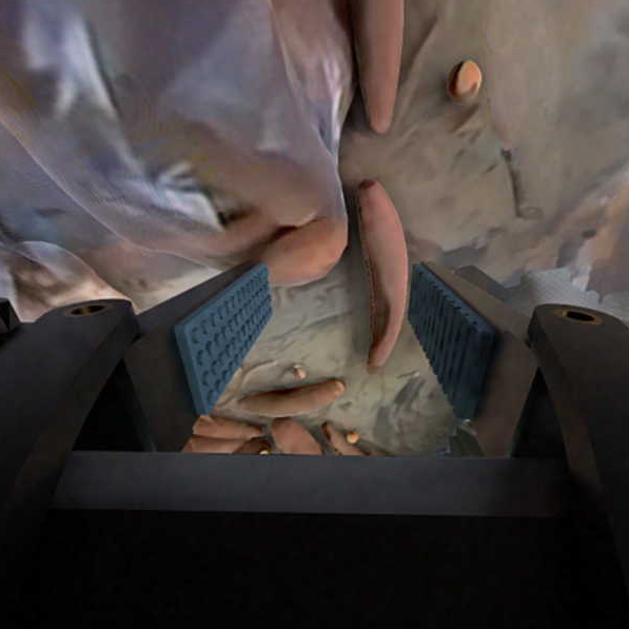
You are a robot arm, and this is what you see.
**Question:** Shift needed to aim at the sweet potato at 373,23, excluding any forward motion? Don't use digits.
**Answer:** right one centimetre / up ten centimetres

